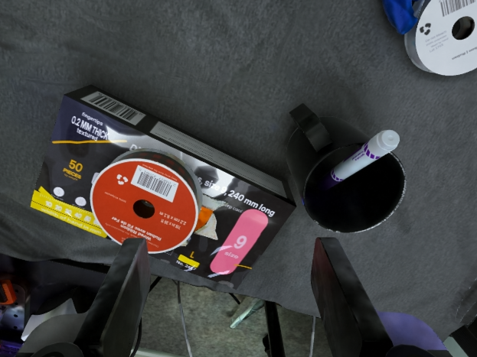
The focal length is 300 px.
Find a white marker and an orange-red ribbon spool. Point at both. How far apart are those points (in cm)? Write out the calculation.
White marker: at (387, 139), depth ≈ 19.1 cm
Orange-red ribbon spool: at (173, 196), depth ≈ 26.6 cm
Difference in the image plane ≈ 15.5 cm
Depth difference = 26.6 - 19.1 = 7.5 cm
Total distance = √(difference in the image plane² + depth difference²) = √(15.5² + 7.5²) = 17.2 cm
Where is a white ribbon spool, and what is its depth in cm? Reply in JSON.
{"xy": [473, 3], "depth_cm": 26.3}
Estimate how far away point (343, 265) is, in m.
0.09
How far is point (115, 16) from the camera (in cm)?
29.0
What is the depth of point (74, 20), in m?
0.29
